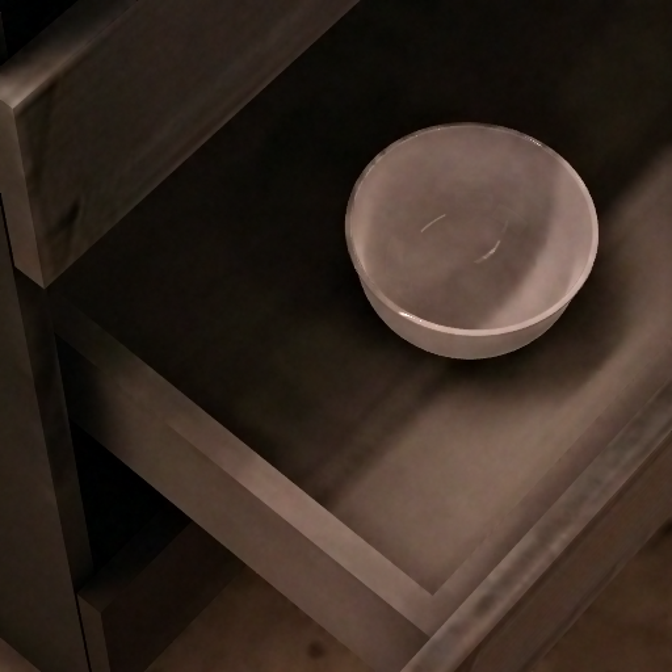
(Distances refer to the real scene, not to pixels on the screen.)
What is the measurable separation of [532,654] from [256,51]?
33.3 centimetres

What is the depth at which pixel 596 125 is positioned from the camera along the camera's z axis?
51.97 inches

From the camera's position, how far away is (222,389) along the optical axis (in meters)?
1.233

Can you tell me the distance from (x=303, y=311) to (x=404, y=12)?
206mm

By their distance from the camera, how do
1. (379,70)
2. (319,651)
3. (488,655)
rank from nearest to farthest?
1. (488,655)
2. (379,70)
3. (319,651)

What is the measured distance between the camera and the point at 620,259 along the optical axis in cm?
127.6

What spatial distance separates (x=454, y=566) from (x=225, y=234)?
0.228 metres

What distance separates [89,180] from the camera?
98.8 centimetres

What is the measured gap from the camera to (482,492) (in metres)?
1.205

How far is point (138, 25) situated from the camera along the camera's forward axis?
942 millimetres

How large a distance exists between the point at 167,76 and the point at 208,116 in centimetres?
5.7

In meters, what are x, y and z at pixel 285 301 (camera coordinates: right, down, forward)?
(-0.027, -0.018, 1.260)

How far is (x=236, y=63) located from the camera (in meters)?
1.034

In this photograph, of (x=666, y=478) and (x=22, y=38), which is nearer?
(x=22, y=38)

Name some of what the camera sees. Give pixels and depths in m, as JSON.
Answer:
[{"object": "bowl", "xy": [487, 222], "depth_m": 1.266}]

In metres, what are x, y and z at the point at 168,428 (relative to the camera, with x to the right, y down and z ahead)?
(-0.080, 0.044, 1.137)

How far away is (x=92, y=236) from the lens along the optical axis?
1.022 meters

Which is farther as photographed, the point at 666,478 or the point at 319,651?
the point at 319,651
